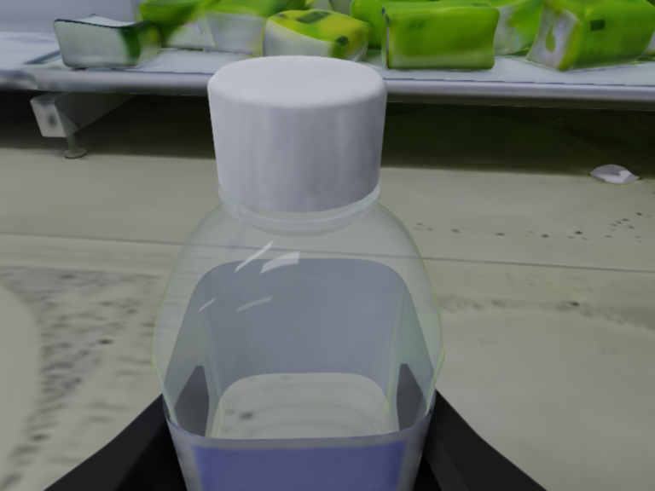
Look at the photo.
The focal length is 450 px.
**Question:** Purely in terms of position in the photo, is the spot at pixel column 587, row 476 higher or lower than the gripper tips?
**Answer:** Lower.

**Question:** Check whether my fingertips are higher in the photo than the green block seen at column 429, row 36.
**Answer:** No.

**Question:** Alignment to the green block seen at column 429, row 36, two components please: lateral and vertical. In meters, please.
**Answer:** 0.122 m right and 0.045 m up.

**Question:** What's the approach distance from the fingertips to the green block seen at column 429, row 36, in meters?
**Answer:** 0.424 m.

